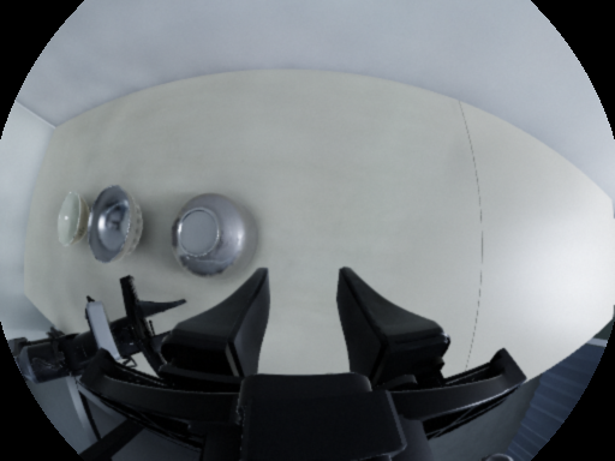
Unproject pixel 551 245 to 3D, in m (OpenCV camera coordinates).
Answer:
(0.638, 0.039, 0.318)

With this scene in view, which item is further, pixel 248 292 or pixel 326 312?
pixel 326 312

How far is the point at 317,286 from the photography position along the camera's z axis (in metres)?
0.318

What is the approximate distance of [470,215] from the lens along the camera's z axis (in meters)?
0.331

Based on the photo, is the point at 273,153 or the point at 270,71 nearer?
the point at 273,153

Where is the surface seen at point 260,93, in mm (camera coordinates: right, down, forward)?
(-94, -272, 371)

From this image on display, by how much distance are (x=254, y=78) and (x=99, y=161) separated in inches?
17.31

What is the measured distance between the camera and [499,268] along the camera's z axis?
1.036 ft

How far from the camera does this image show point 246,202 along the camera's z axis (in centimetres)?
33.8

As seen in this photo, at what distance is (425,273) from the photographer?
31.8 centimetres

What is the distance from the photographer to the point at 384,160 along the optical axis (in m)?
0.347

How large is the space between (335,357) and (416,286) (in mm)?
169

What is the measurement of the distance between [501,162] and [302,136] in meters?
0.451

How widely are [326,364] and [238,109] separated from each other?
18.62 inches

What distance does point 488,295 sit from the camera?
0.309 m

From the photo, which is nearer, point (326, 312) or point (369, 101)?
point (326, 312)

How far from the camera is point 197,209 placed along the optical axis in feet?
0.878

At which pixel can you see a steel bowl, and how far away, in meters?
[118,222], 0.324 meters
